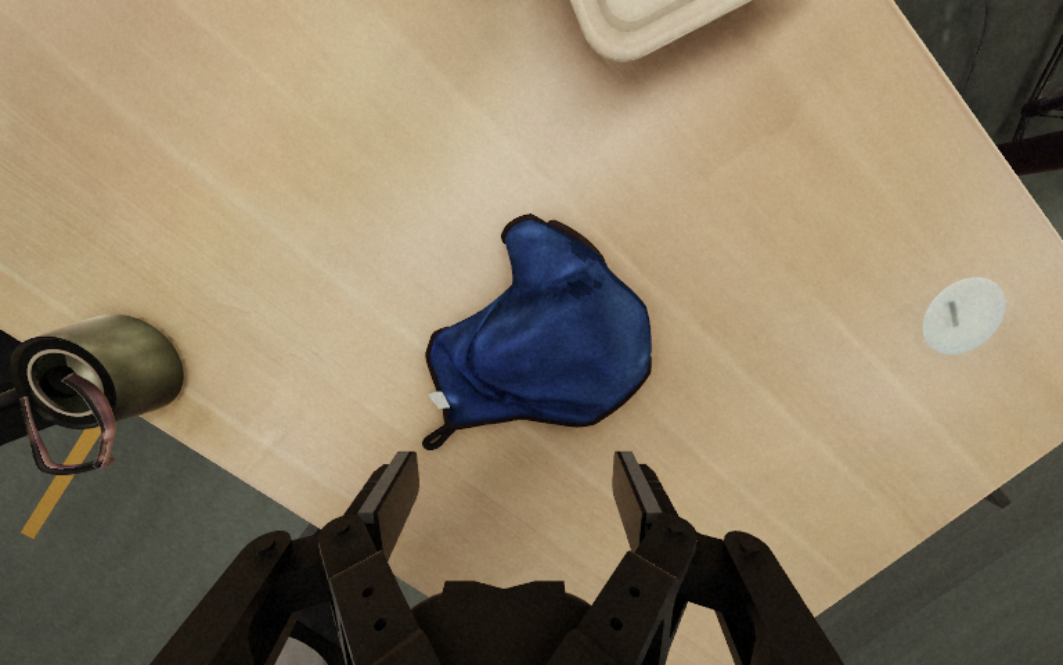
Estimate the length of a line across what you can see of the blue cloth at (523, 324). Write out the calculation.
Actual size ~ 18.0 cm
Edges: (429, 339), (646, 306)
Size in the image = sqrt((646 - 429)**2 + (339 - 306)**2) = 219 px
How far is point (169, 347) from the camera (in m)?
0.31
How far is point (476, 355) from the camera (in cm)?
25.0
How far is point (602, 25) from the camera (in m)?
0.21
